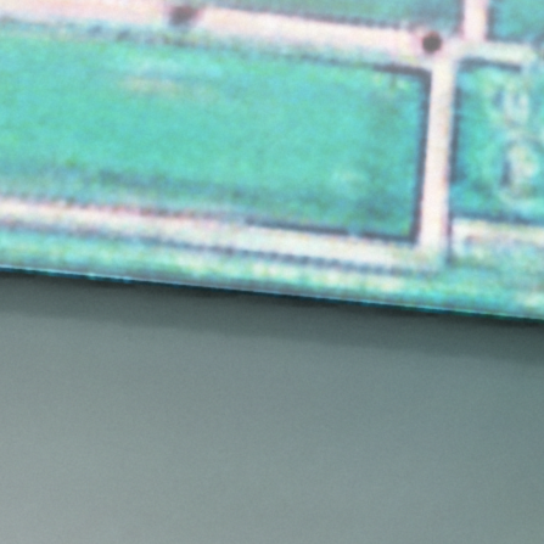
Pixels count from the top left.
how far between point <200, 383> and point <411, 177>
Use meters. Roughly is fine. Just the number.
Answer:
0.03
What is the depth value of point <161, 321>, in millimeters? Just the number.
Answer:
147
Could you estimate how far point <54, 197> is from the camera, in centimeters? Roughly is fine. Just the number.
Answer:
14
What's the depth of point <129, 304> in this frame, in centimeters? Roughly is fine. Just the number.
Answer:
15
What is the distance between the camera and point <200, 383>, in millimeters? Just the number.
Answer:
145
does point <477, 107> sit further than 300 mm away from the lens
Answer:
No.
